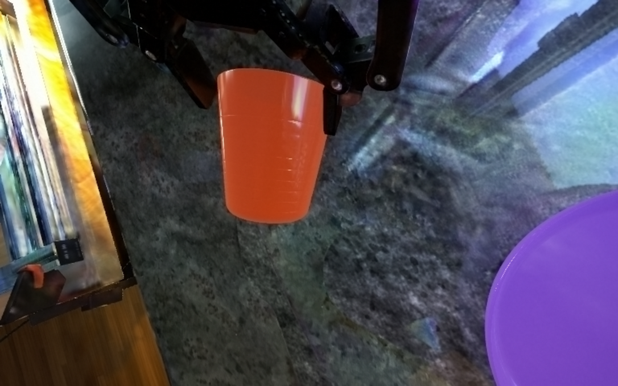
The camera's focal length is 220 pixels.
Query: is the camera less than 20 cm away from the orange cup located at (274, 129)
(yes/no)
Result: yes
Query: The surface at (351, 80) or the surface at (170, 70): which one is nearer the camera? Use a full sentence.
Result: Weighing the surface at (351, 80) against the surface at (170, 70) for camera distance, the nearer is the surface at (351, 80).
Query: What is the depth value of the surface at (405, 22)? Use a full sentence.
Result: The photo places the surface at (405, 22) at a depth of 6.8 cm.
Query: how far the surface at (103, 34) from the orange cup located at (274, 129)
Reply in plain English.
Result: Straight-line distance, the surface at (103, 34) to the orange cup located at (274, 129): 9.8 cm.
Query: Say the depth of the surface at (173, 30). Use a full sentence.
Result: The estimated depth of the surface at (173, 30) from the camera is 10.9 cm.
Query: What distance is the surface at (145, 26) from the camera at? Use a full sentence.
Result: The camera is separated from the surface at (145, 26) by 9.5 cm.
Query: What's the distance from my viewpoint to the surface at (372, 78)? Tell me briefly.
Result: The scene depth at the surface at (372, 78) is 9.0 cm.
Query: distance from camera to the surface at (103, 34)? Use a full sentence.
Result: The distance from the camera to the surface at (103, 34) is 11.3 cm.
